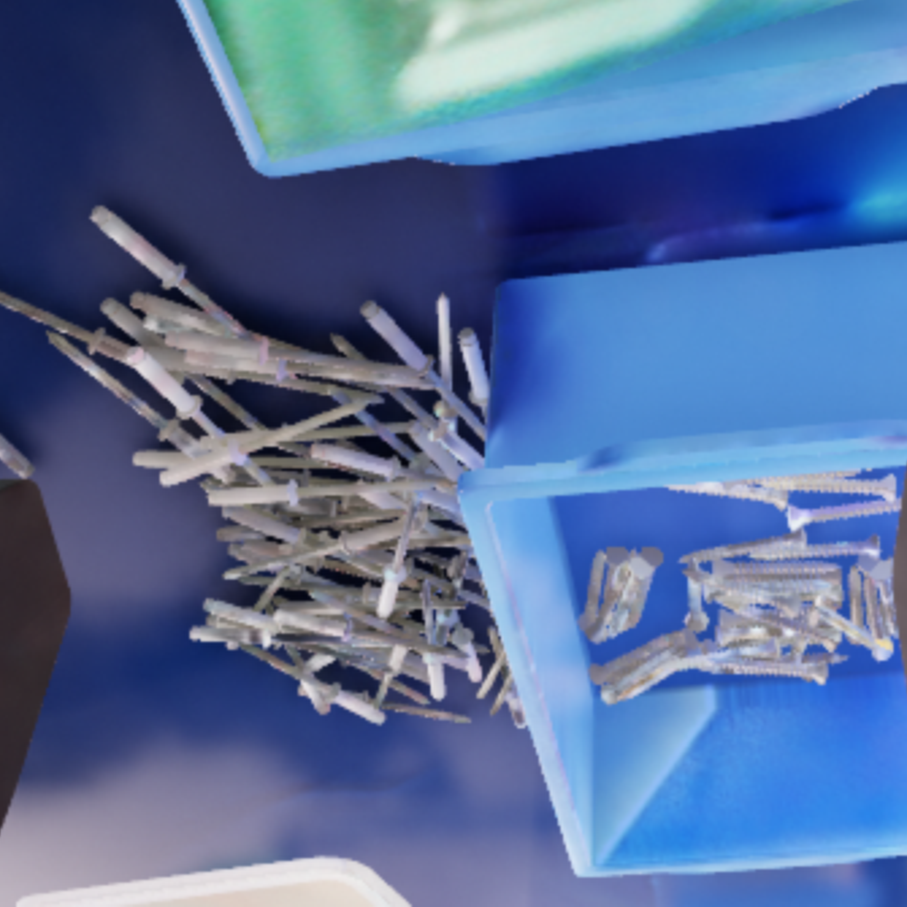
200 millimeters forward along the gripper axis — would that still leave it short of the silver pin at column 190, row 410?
no

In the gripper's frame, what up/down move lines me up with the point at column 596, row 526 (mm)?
99 millimeters down

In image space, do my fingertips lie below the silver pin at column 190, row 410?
yes

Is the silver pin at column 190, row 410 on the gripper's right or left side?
left

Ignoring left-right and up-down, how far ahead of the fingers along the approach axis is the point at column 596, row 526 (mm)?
roughly 135 millimeters

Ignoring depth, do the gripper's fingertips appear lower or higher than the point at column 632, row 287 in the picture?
lower

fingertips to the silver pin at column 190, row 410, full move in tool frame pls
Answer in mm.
70 millimeters to the left, 56 millimeters down and 114 millimeters forward

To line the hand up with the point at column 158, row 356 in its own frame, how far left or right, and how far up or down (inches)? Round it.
3 inches to the left and 2 inches down

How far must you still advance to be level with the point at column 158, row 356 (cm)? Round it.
roughly 11 centimeters

